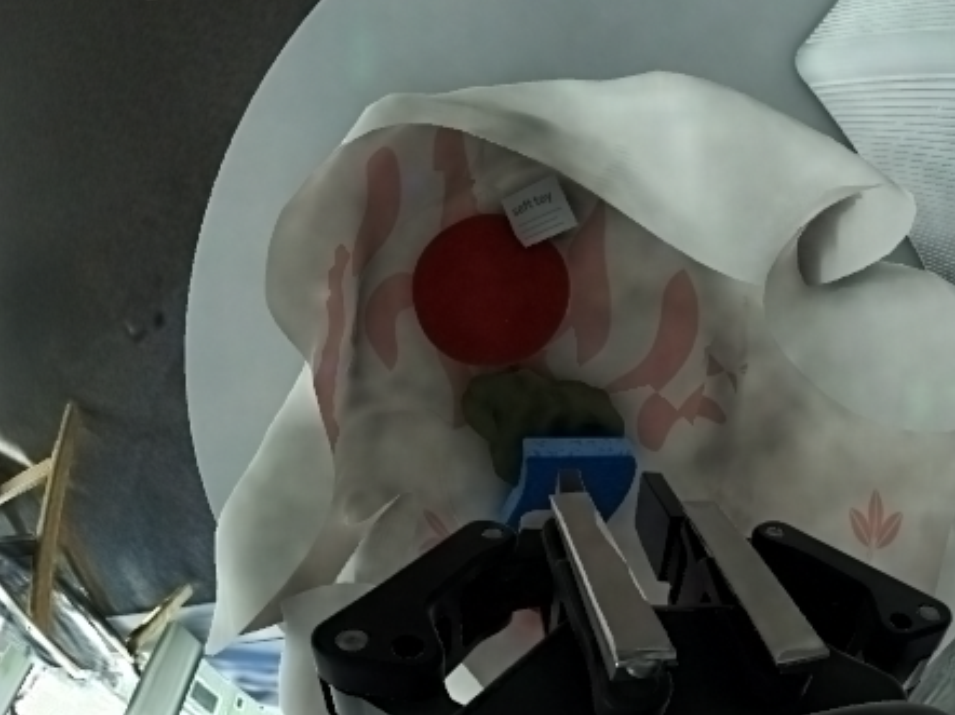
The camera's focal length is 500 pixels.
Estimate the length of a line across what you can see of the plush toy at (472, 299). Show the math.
Actual size ≈ 7.1 cm
Edges: (420, 325), (561, 255)
Apparent size = √((561 − 420)² + (325 − 255)²) = 157 px
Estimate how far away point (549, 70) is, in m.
0.222
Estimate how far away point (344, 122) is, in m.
0.227
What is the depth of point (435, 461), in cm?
31.0
